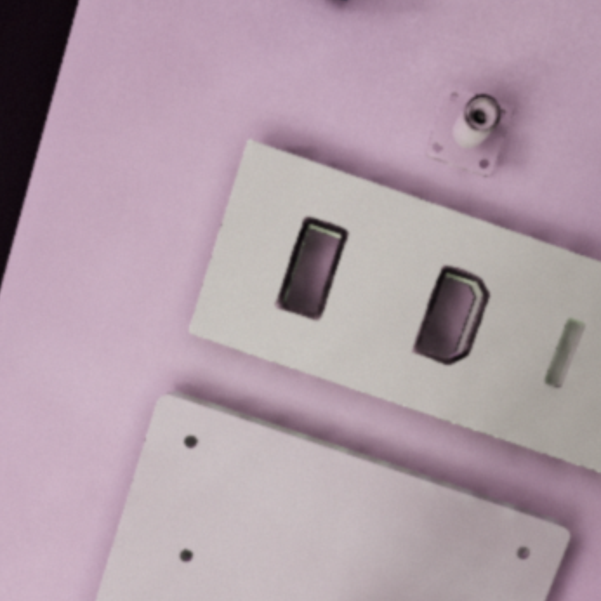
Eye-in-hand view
Estimate depth: the spot at pixel [143, 391]. Answer in cm.
Around 19.3 cm.
distance the spot at pixel [466, 169] and the spot at pixel [306, 350]
Answer in cm.
6.0 cm
please estimate depth for the spot at pixel [341, 134]
Answer in cm.
Depth: 19.4 cm.
Can you estimate how far the spot at pixel [143, 391] is from the spot at pixel [341, 134], in cm?
Around 8.3 cm, point to point.
What's the as-the-crow-flies distance from the spot at pixel [172, 99] to the spot at pixel [271, 544], in cm?
11.5 cm or so.
What is the depth value of the spot at pixel [271, 544], in cm?
18.1 cm, roughly.
What's the camera depth reading for the spot at pixel [306, 350], in cm?
Roughly 18.3 cm.
How much distance separates the camera from the spot at pixel [561, 65], in cm?
Its depth is about 19.3 cm.
